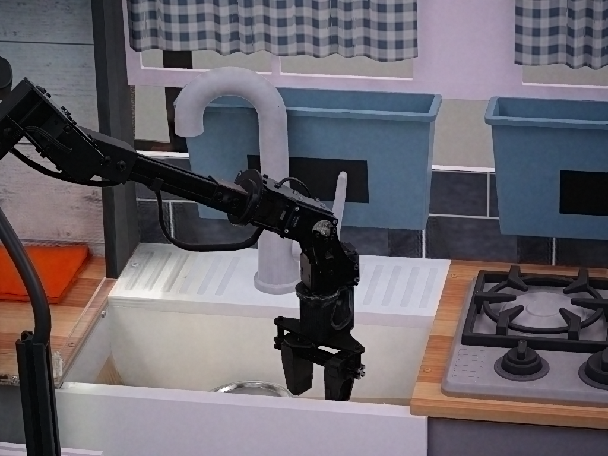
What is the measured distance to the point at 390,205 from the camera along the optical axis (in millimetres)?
2003

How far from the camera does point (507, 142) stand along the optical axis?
6.367ft

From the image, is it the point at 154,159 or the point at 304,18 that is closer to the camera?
the point at 154,159

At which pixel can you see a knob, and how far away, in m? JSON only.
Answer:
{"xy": [529, 363], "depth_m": 1.820}

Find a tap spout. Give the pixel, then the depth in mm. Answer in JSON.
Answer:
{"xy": [276, 158], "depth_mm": 1955}

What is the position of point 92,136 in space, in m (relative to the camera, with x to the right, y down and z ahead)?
(-0.170, -0.073, 1.686)

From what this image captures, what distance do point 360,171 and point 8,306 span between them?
0.36m

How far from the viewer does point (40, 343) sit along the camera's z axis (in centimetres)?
147.1

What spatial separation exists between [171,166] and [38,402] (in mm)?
315

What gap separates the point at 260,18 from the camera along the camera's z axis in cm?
197.4

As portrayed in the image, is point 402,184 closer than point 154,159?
No

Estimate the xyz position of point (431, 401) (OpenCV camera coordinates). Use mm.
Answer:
(110, 150, 1812)

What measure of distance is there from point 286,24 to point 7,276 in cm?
36.9

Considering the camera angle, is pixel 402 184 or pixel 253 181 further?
pixel 402 184

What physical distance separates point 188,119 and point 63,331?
0.750 ft

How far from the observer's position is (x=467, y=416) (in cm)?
180.4

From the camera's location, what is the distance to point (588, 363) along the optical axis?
5.955 ft

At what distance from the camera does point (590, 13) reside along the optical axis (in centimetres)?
190.7

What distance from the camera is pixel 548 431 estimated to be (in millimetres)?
1801
